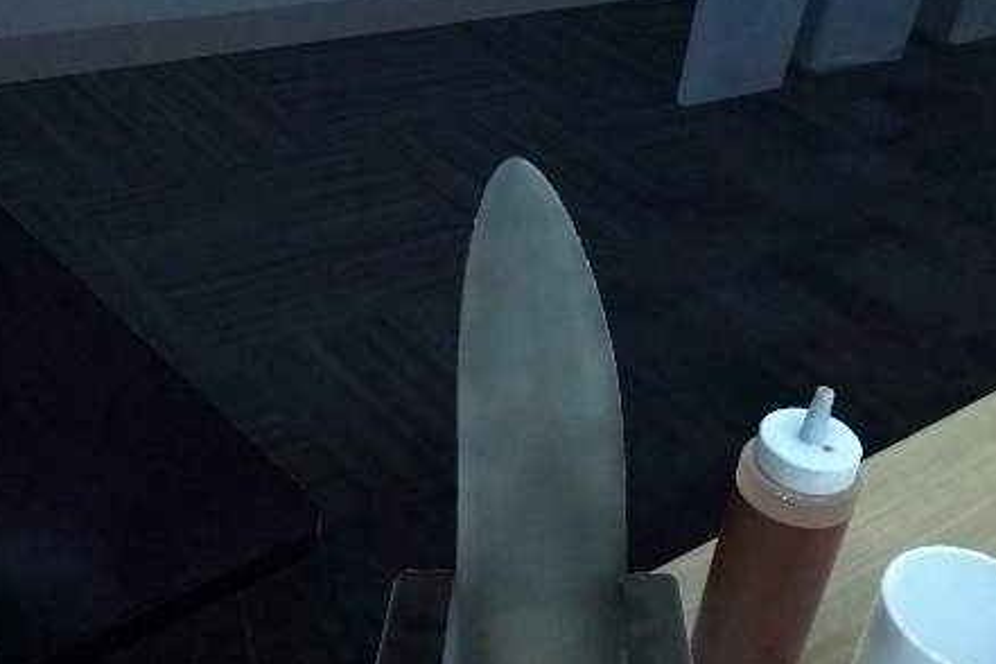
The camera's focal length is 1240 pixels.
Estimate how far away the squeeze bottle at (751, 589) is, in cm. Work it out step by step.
Actual size ~ 4.7 cm
Edge pixels: (707, 574), (818, 612)
Size in the image = sqrt((818 - 707)**2 + (612 - 574)**2) = 117 px
Depth = focal length * actual size / size in the image = 1240 * 4.7 / 117 = 49.8 cm
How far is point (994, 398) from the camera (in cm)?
81.4
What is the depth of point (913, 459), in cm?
74.3
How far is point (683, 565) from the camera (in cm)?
63.6
